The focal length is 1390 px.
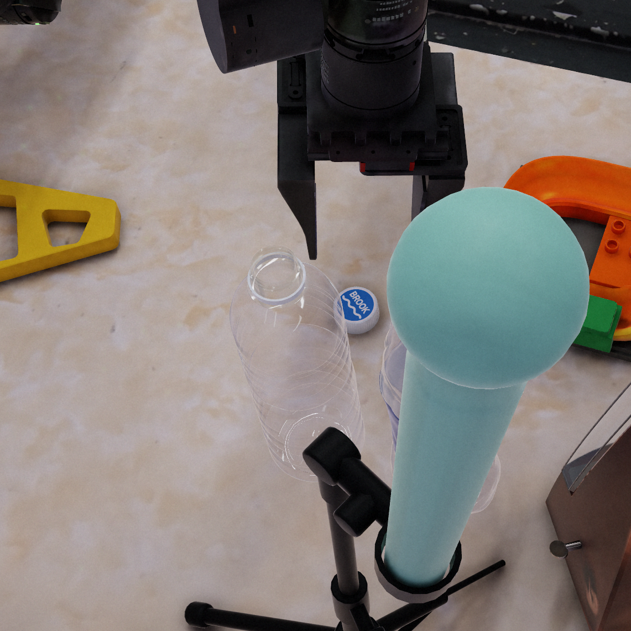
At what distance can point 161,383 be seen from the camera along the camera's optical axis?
36.44 inches

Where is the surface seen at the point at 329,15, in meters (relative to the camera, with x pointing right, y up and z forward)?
(0.007, 0.161, 0.745)

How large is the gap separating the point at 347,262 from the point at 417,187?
0.438ft

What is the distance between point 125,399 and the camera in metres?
0.922

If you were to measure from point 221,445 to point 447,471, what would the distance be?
50.8 centimetres

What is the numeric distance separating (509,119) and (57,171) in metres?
0.334

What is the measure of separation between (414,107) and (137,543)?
319 mm

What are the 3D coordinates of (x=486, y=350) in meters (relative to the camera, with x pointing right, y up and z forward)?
(0.038, -0.008, 0.310)

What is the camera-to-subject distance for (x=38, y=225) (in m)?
0.982

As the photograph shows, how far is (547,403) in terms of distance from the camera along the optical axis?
2.910ft

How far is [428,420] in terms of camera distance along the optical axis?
37.1 centimetres

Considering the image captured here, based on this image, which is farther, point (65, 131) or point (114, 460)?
point (65, 131)

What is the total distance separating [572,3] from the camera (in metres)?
1.055

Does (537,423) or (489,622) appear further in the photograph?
(537,423)

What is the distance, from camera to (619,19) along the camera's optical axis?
1.042m

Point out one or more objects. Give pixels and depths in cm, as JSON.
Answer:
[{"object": "green rod", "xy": [463, 306], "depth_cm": 30.7}, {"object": "clear bottle", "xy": [291, 391], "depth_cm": 76.4}]

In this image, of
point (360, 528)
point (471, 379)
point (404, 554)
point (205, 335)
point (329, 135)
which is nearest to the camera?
point (471, 379)

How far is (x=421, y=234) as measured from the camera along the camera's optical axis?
0.317 metres
